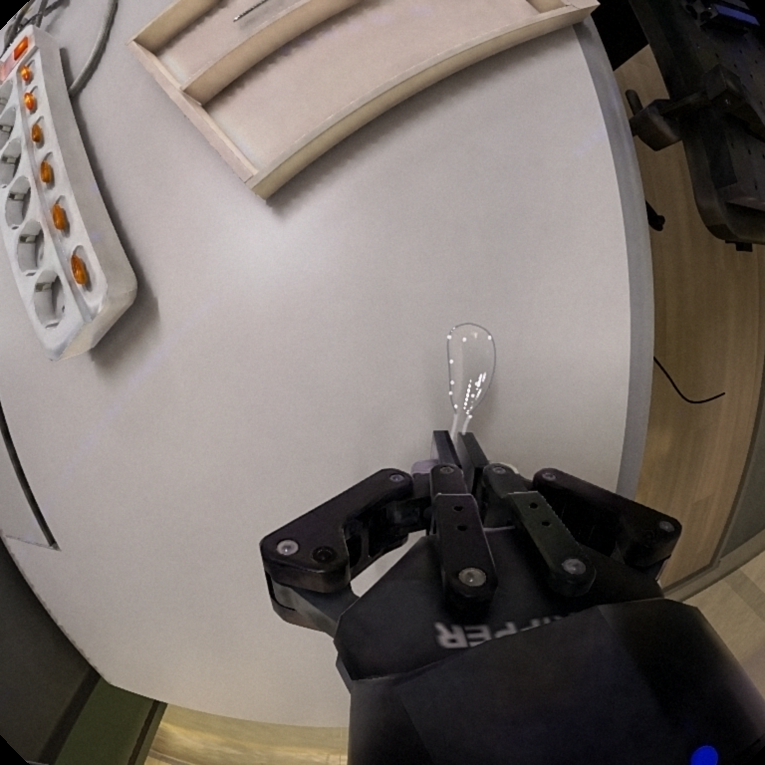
**Question:** What three-part shift, in the hand's frame, reaches the white power strip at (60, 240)? A rough figure will do.
**Answer:** Left 23 centimetres, then up 12 centimetres, then forward 1 centimetre.

